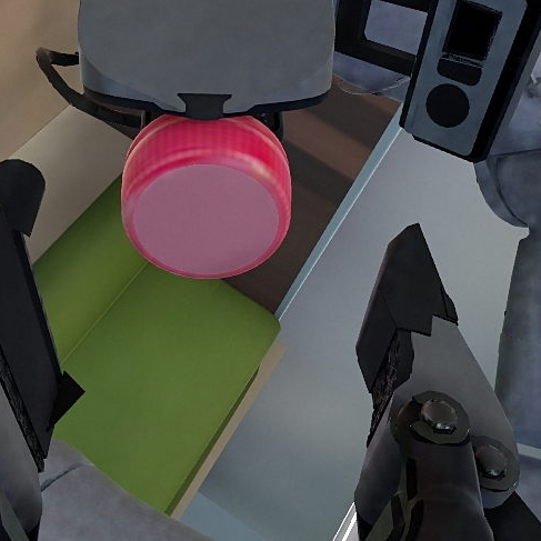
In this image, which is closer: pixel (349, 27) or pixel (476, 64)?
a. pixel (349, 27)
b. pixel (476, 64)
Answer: b
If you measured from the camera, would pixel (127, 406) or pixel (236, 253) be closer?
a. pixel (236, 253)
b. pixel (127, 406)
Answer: a
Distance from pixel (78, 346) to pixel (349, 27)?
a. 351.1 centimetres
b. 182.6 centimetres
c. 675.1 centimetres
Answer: b
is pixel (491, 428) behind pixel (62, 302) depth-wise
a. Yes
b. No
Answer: b
